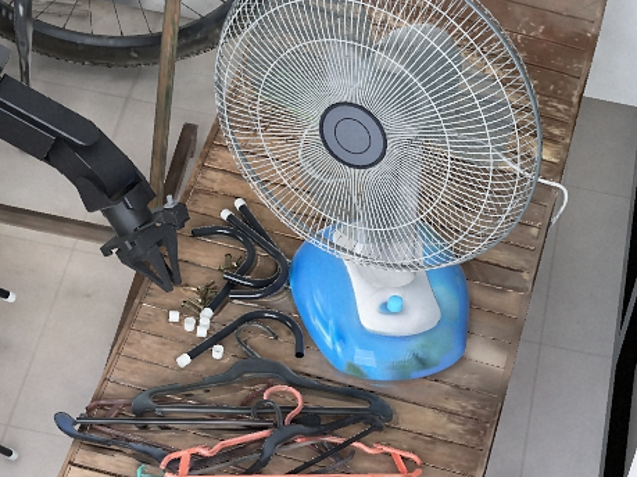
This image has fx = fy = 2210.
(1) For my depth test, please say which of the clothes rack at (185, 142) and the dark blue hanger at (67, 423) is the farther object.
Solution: The clothes rack
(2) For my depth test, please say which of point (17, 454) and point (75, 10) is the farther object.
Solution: Point (75, 10)
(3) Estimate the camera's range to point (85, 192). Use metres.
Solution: Around 2.96 m
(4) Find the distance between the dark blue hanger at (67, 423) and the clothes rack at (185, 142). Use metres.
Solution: Around 0.93 m
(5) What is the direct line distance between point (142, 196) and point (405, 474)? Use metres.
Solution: Around 0.52 m
